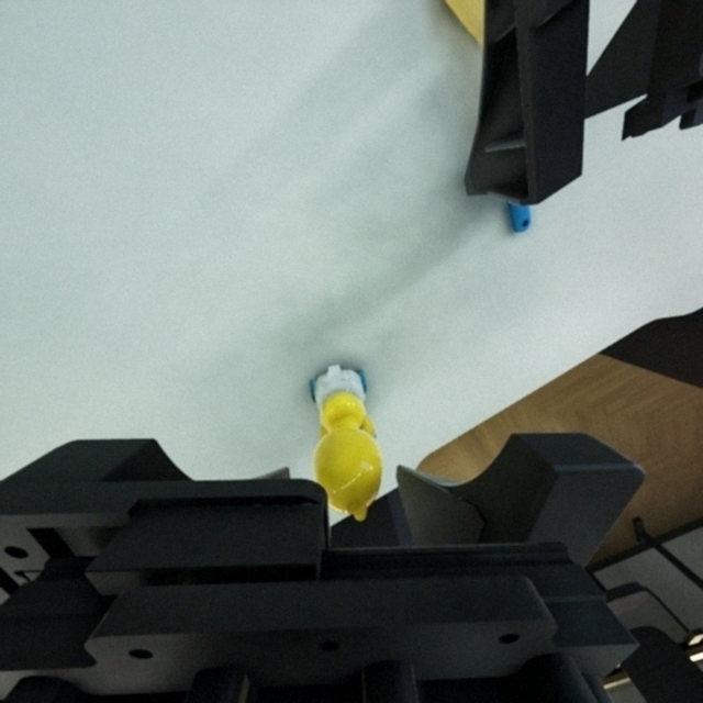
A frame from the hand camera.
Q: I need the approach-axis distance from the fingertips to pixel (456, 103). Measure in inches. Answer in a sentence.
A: The forward distance from the fingertips along the approach axis to pixel (456, 103) is 3.5 inches.
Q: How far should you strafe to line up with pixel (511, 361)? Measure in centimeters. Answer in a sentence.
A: The left/right displacement of pixel (511, 361) relative to the tool tip is 19.5 centimeters to the right.
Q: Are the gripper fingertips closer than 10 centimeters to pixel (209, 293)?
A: No
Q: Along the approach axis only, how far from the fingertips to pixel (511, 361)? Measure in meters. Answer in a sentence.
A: The approach depth from the fingertips to pixel (511, 361) is about 0.111 meters.
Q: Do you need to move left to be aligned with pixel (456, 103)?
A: No
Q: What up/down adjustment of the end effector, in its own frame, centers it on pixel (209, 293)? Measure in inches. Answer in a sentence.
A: In the tool frame, the vertical correction needed to align with pixel (209, 293) is 4.4 inches up.
